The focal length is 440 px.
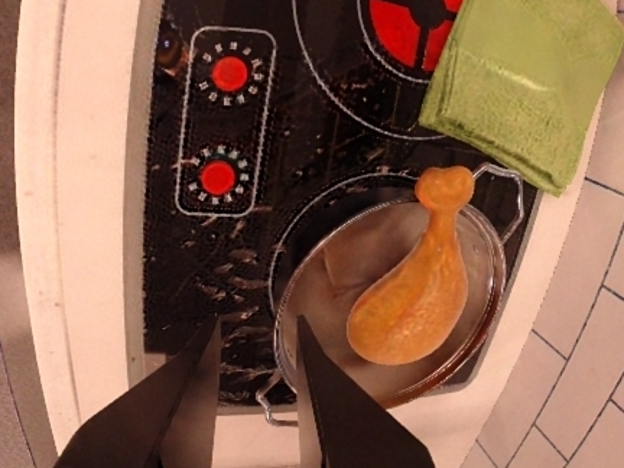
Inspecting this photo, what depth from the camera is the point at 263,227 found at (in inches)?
6.57

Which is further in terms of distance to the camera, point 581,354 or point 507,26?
point 581,354

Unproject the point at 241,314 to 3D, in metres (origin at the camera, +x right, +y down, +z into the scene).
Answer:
(-0.029, 0.034, 0.179)

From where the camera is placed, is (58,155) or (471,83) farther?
(471,83)

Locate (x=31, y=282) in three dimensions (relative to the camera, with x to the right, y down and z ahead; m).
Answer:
(-0.113, 0.020, 0.151)

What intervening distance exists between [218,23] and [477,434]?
12.00 inches

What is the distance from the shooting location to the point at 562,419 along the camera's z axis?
0.22 metres

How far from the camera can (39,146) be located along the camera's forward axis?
0.438 ft

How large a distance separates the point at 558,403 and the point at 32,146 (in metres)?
0.29

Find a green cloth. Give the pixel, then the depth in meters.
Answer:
(516, 36), 0.157 meters

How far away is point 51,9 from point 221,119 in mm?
74

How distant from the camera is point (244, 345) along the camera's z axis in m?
0.19

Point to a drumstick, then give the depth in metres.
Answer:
[396, 322], 0.158 metres

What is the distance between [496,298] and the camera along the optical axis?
0.18m

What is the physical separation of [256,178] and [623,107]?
196mm

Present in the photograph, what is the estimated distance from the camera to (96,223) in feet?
0.49

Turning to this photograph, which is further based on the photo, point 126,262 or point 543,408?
point 543,408

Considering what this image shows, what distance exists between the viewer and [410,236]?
7.40 inches

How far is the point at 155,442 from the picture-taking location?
0.258ft
